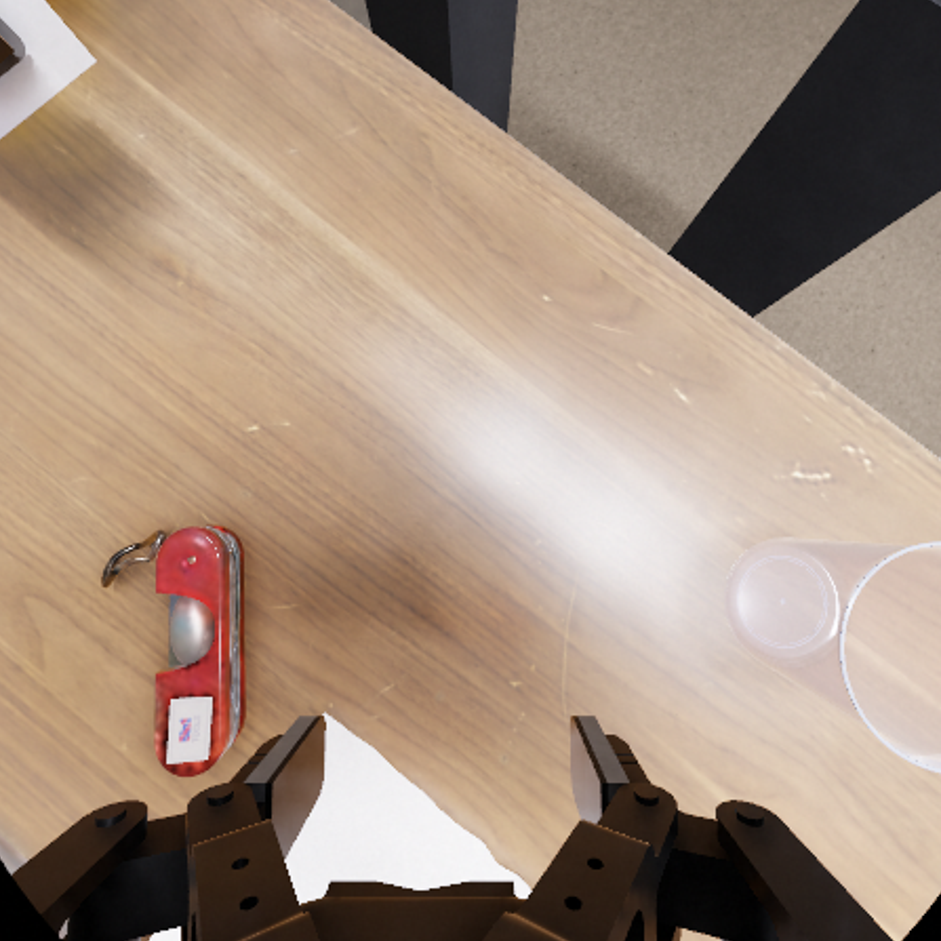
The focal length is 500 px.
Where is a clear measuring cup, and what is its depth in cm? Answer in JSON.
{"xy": [834, 607], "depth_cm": 17.9}
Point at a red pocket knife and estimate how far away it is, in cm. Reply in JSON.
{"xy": [196, 662], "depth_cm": 23.3}
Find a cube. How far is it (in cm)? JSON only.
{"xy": [32, 15], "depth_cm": 16.7}
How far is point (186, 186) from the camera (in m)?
0.286
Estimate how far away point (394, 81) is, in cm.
29.4
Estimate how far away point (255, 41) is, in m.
0.296
